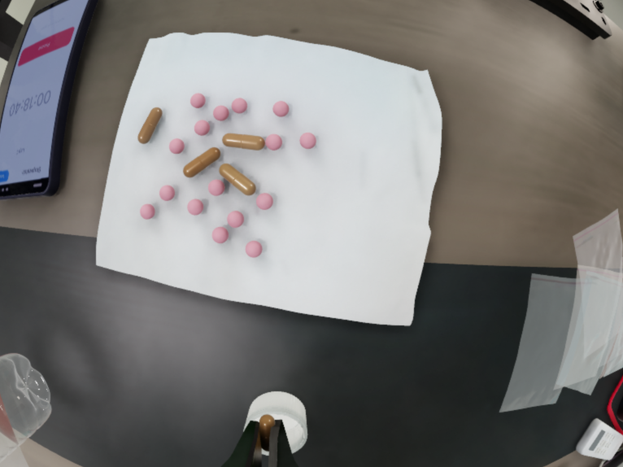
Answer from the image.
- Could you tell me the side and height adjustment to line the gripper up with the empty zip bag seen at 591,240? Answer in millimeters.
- Right: 232 mm and up: 91 mm.
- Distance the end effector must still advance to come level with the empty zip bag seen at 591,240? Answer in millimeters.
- 26 mm.
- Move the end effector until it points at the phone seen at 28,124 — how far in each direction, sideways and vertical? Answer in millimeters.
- Left: 166 mm and up: 170 mm.
